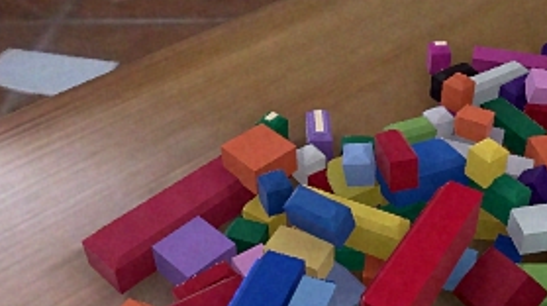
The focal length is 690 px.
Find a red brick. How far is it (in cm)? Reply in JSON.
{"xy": [138, 228], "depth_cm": 19.0}
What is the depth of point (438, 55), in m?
0.267
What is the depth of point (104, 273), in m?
0.188
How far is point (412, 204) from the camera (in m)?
0.198
